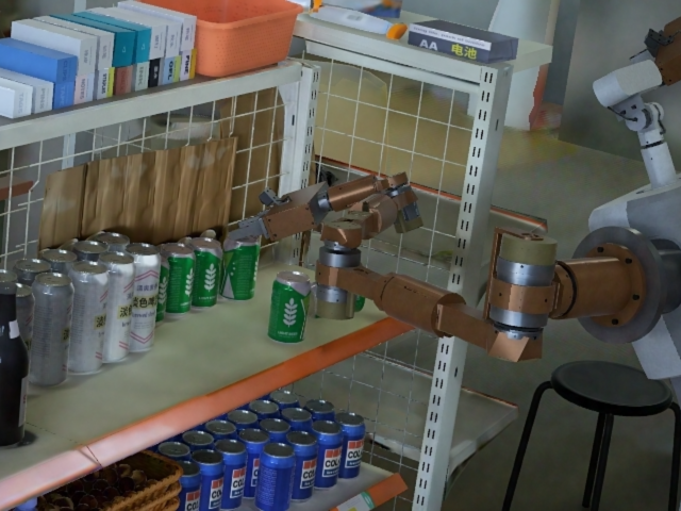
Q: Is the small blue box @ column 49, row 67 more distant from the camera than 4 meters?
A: No
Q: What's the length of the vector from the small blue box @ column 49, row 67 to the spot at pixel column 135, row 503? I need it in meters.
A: The direct distance between the small blue box @ column 49, row 67 and the spot at pixel column 135, row 503 works out to 0.7 meters.
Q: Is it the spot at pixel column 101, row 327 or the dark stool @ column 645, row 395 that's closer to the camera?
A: Of the spot at pixel column 101, row 327 and the dark stool @ column 645, row 395, the camera is closer to the spot at pixel column 101, row 327.
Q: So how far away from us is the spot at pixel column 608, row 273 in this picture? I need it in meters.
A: The spot at pixel column 608, row 273 lies at roughly 2.6 meters from the camera.
